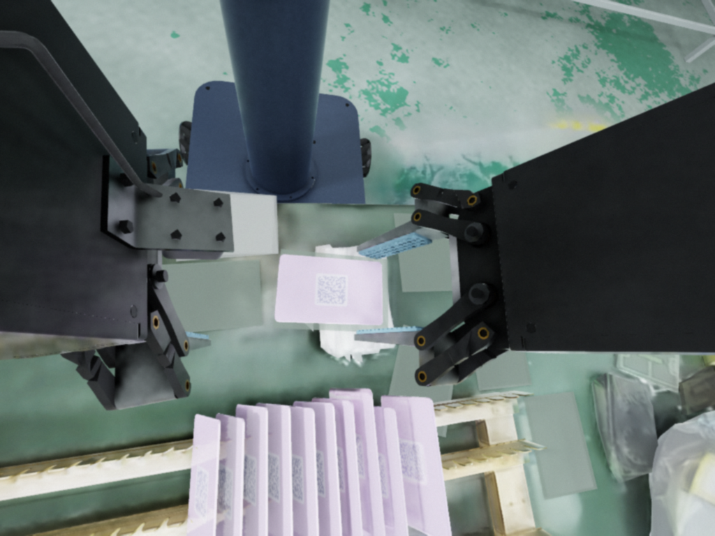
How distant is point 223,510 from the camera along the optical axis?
0.621 ft

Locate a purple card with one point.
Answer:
[318,291]

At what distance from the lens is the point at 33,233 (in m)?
0.070

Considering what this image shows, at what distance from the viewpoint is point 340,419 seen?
0.207 m

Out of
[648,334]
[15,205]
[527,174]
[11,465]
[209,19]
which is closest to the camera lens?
[15,205]

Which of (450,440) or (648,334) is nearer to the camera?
(648,334)

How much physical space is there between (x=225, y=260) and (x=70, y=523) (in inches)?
8.52

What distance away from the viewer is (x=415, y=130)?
4.495 feet

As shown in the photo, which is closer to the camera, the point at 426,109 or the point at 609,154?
the point at 609,154

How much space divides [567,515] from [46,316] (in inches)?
16.47

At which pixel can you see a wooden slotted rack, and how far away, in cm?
(510,488), 26.9 cm

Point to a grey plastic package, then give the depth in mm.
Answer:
(621,428), 317 mm

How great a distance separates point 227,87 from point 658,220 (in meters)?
1.059

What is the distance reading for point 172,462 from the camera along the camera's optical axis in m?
0.222

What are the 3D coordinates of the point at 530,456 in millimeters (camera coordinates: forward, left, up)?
(301, -170, -186)

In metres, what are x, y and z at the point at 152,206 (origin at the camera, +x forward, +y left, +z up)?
(0.118, 0.079, 0.024)

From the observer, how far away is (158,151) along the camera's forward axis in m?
0.181

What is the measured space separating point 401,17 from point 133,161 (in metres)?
1.934

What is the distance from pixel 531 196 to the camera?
0.148m

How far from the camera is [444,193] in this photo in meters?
0.192
